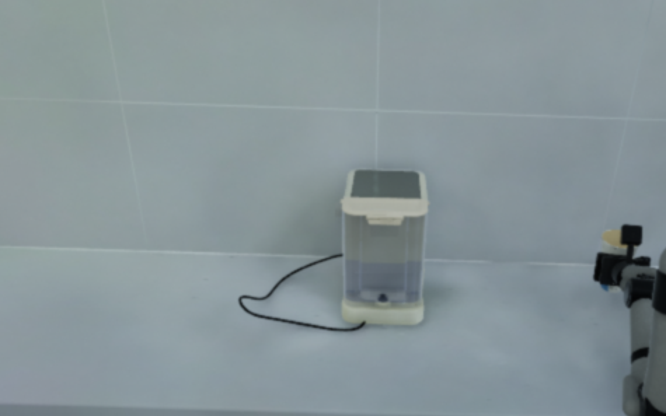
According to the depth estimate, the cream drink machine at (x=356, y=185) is 5 ft from the camera.
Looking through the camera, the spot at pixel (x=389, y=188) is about 5 ft away.
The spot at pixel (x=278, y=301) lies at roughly 5 ft from the camera.
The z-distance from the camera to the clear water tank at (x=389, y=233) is 4 ft.
